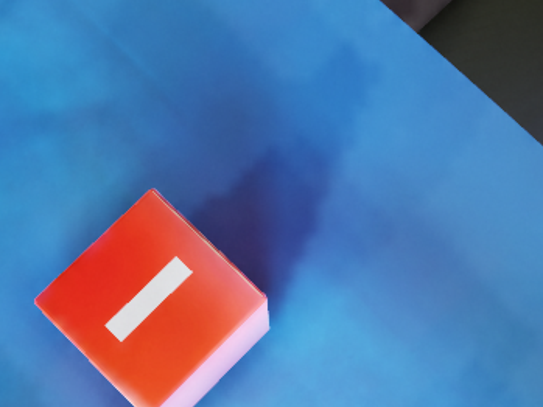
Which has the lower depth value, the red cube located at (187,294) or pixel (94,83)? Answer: the red cube located at (187,294)
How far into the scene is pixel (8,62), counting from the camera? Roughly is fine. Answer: 10 inches
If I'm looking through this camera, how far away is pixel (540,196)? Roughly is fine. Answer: 9 inches
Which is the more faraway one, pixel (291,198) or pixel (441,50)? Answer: pixel (441,50)
